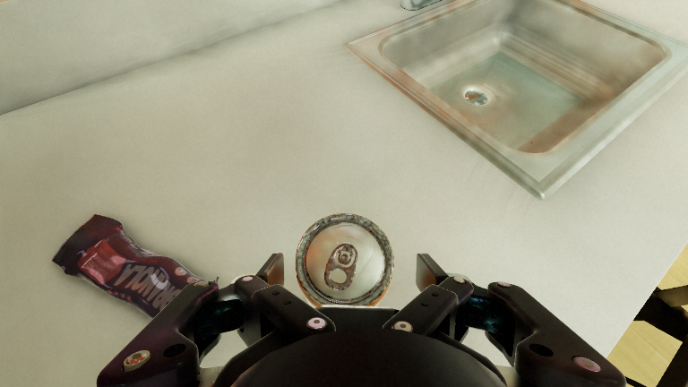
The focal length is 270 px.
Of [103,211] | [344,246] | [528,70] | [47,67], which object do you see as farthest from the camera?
[528,70]

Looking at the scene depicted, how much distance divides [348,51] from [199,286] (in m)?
0.42

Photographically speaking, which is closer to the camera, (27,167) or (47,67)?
(27,167)

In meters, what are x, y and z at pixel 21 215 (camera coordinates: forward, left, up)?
(0.268, 0.326, -0.022)

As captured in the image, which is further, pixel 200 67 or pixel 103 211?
pixel 200 67

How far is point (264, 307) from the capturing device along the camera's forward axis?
0.321 feet

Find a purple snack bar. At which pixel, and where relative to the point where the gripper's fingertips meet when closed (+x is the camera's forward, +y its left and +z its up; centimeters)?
(141, 278), offset (3.7, 17.3, -2.4)

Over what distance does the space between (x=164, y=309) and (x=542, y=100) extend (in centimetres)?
68.2

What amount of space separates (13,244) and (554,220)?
1.743 ft

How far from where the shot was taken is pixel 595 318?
0.740 ft

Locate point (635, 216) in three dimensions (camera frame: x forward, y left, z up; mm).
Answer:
(277, -305, -24)

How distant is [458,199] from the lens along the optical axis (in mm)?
285

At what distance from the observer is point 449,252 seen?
254mm

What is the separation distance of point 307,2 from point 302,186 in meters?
0.39

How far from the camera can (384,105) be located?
36.1 centimetres

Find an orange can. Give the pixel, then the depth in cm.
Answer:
(357,271), 14.2 cm

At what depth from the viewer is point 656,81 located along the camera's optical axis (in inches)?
15.55

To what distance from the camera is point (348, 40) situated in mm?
443

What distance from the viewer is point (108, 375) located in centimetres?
6.8
